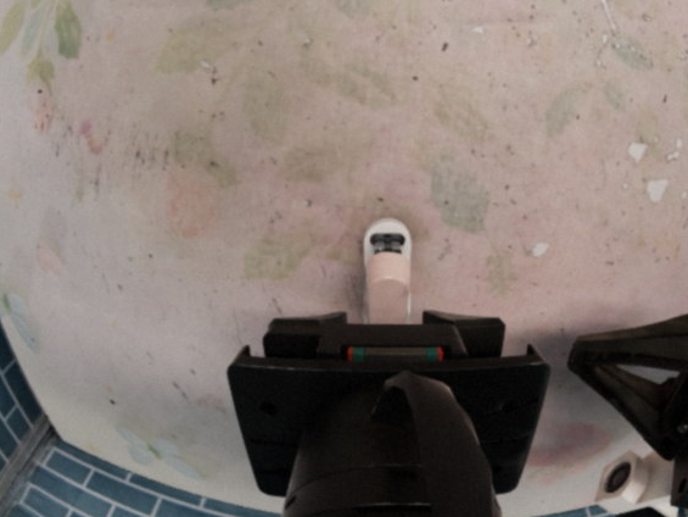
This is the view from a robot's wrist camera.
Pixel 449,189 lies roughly 8.4 centimeters from the fingertips.
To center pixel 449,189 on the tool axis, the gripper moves 3.6 centimeters to the right and 7.4 centimeters up.
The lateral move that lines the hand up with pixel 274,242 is 6.7 centimeters to the left.
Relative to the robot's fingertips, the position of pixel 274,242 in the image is higher.
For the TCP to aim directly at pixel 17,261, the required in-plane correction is 34.6 centimeters to the left and 2.2 centimeters up.
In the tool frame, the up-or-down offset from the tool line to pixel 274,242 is 4.2 centimeters up.
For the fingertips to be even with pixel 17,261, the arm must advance 2.2 centimeters.
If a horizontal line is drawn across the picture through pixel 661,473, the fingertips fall above it.
